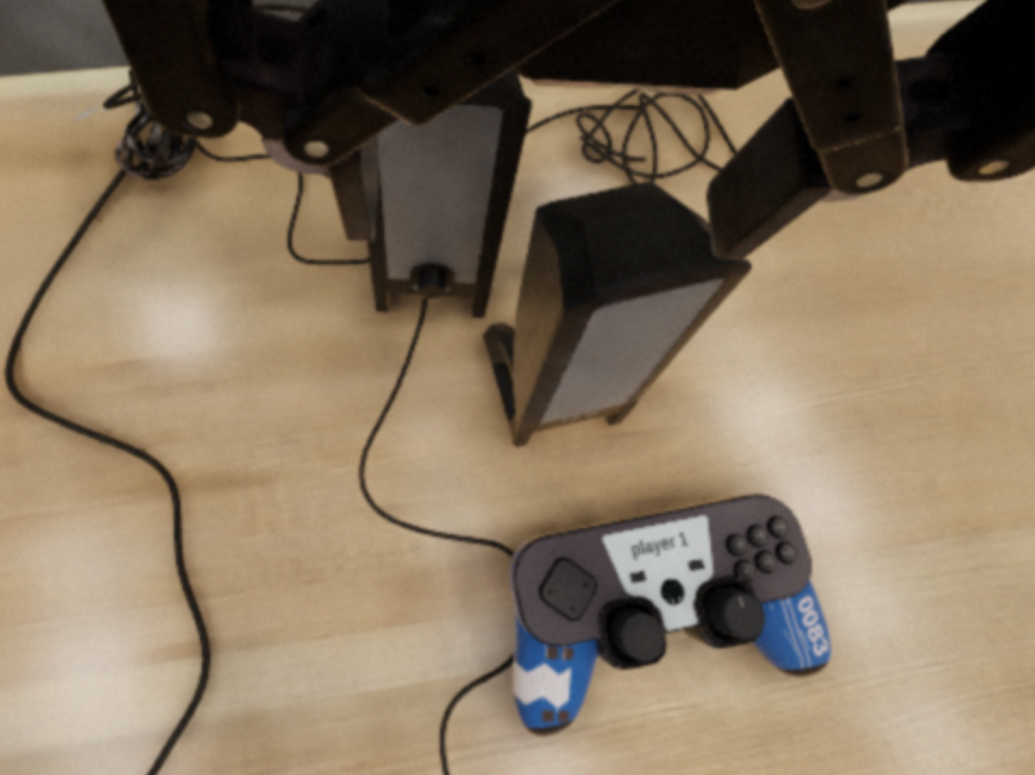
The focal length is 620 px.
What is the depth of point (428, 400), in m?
0.345
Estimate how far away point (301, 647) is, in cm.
30.4
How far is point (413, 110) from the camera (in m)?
0.091
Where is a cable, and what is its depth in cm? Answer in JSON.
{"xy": [589, 142], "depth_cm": 38.4}
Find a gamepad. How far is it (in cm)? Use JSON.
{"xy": [720, 559], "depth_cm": 28.6}
